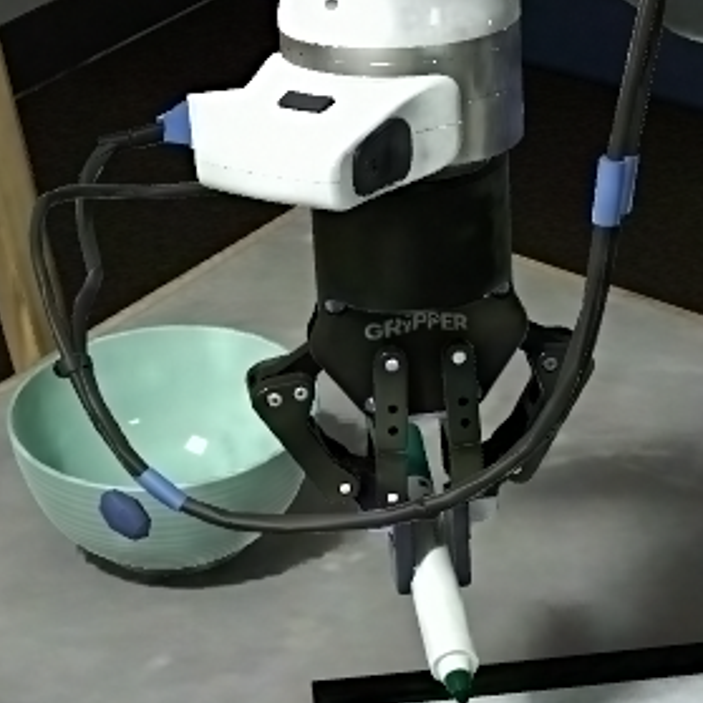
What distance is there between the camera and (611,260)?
0.833m

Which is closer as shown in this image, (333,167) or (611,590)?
(333,167)

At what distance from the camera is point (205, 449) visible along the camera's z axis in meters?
1.314

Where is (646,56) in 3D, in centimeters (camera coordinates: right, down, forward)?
(9.3, -9.3, 81.3)

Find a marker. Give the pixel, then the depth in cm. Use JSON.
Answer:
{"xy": [442, 633], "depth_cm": 98.3}

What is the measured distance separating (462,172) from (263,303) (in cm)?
54.8

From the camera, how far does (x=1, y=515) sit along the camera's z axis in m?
1.303

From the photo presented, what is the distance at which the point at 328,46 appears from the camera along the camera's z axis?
908mm

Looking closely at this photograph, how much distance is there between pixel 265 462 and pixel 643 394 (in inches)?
10.36

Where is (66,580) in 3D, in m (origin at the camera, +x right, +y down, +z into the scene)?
(-0.137, 0.110, 1.252)

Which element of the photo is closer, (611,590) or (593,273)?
(593,273)

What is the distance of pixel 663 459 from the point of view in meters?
1.316

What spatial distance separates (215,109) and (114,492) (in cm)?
18.8

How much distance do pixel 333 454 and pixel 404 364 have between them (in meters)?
0.057

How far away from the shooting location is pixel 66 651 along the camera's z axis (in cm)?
120.3

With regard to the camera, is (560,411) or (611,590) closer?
(560,411)

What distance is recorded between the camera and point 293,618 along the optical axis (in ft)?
3.989

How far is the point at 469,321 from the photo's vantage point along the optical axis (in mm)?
976
